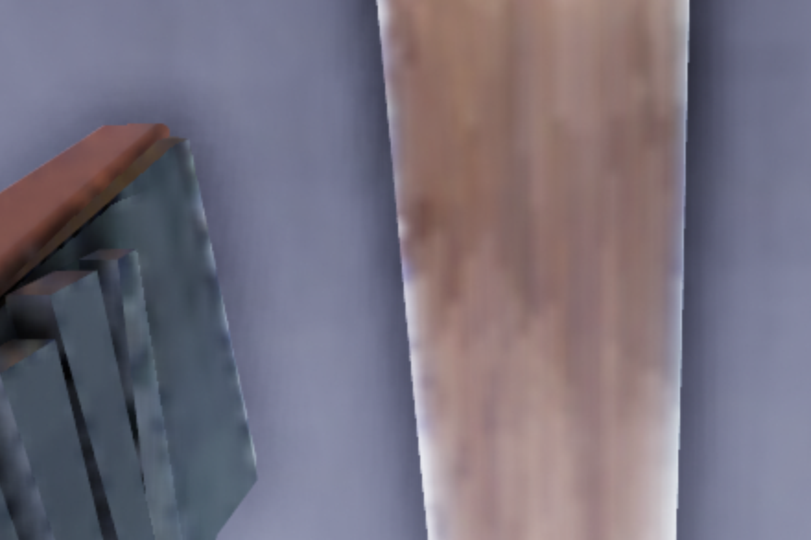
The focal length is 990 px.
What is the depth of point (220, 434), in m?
0.066
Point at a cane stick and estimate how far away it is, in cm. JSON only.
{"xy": [526, 159], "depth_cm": 5.7}
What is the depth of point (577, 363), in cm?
6.3
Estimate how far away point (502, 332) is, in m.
0.062
